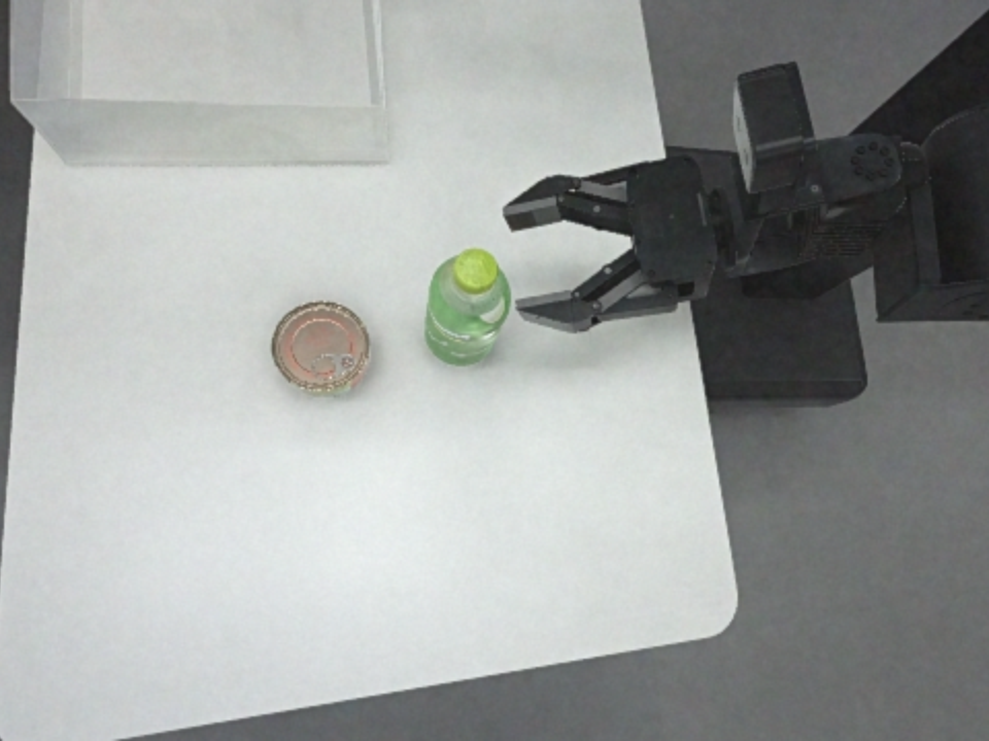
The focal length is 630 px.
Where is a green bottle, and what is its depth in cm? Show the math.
Position in the image: (456, 324)
Edge pixels: (427, 302), (502, 324)
Size in the image = √((502 - 427)² + (324 - 302)²) = 78 px
True size ≈ 5.7 cm
Distance = focal length × true size / size in the image = 630 × 5.7 / 78 = 46.0 cm
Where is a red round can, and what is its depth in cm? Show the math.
Position in the image: (318, 365)
Edge pixels: (271, 348), (370, 348)
Size in the image = 370 - 271 = 99 px
True size ≈ 7.6 cm
Distance = focal length × true size / size in the image = 630 × 7.6 / 99 = 48.4 cm
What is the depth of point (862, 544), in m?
1.491
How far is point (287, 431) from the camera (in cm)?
51.8
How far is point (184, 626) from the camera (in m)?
0.470
